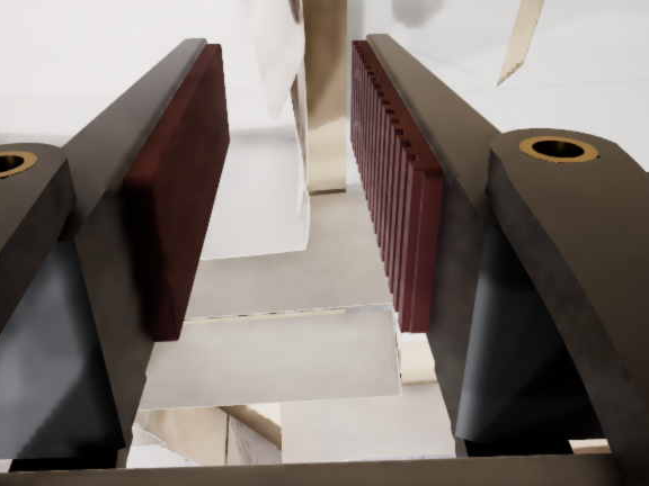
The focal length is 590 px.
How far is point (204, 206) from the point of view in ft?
0.297

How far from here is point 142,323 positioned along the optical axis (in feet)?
0.211

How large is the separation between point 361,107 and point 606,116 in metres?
0.102

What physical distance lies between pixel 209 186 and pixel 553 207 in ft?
0.218

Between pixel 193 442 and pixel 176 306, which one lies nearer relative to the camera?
pixel 176 306

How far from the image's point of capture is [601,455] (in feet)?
0.090

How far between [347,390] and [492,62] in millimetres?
143

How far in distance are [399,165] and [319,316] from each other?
20.2cm

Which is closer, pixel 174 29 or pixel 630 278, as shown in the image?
pixel 630 278

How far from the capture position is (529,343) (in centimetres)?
5.2

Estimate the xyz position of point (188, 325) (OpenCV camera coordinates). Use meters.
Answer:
(-0.063, 0.038, 0.270)

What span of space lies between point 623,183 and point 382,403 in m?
0.320

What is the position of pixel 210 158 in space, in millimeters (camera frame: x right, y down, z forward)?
(-19, -14, 98)

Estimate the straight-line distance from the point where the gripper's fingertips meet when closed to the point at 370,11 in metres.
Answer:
0.035

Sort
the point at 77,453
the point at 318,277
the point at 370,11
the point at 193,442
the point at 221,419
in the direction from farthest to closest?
the point at 221,419 → the point at 193,442 → the point at 318,277 → the point at 370,11 → the point at 77,453

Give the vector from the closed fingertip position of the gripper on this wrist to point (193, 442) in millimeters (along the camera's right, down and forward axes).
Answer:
(-67, 143, 206)

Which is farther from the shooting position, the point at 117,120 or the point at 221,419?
the point at 221,419

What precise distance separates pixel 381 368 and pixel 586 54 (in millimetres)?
144

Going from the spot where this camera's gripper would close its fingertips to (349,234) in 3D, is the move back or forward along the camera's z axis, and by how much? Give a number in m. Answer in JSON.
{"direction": "forward", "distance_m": 0.064}

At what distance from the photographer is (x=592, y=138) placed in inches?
2.00

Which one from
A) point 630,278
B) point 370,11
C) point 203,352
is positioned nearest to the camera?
point 630,278

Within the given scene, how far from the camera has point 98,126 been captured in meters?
0.070

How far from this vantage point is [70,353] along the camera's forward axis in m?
0.050

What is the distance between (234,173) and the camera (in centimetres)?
16.8

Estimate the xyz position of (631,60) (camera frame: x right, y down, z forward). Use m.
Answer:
(0.081, -0.048, 0.157)

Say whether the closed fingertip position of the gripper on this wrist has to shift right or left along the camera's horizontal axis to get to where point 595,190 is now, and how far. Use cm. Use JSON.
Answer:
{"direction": "right", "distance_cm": 2.6}

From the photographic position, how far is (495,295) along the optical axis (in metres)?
0.049
